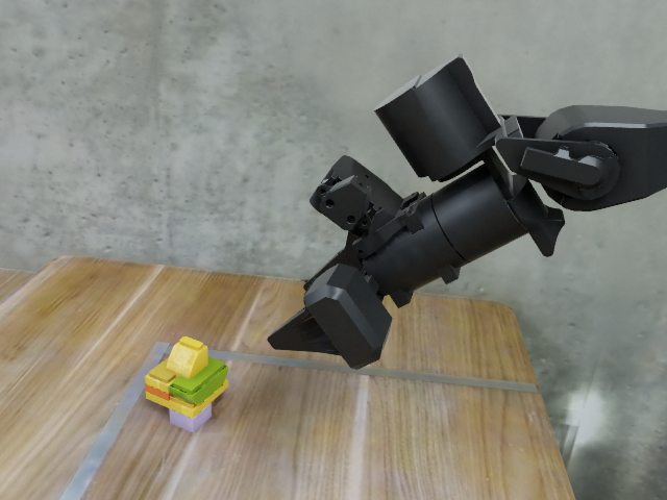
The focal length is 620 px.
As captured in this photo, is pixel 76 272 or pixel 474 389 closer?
pixel 474 389

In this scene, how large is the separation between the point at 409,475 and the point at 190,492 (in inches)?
8.52

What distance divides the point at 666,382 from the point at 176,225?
2.744 feet

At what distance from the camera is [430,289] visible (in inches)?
39.22

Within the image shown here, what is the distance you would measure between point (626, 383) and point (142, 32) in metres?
0.933

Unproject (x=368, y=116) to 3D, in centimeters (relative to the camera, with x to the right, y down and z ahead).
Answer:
(5.0, -19.3, 89.7)

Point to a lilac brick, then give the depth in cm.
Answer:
[198,422], 66.7 cm

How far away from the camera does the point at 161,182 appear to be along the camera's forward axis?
3.191 ft

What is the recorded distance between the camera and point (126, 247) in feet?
3.362

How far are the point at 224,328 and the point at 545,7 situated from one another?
1.983 feet

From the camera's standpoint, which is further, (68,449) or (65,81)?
(65,81)

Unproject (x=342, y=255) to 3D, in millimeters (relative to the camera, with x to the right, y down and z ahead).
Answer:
(8, 5, 536)

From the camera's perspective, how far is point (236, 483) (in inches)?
23.82

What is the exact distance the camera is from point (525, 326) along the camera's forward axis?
1.005 m

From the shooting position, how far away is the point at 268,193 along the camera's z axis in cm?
96.0

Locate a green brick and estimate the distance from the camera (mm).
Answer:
(203, 384), 662 mm

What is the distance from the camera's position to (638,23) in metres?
0.812

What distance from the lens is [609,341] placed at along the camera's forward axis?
1000mm

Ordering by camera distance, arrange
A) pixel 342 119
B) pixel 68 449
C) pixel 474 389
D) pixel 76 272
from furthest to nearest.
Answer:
pixel 76 272
pixel 342 119
pixel 474 389
pixel 68 449

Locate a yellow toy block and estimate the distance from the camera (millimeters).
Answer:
(166, 379), 658 millimeters

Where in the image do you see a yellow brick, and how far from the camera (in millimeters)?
(192, 356), 663 millimeters
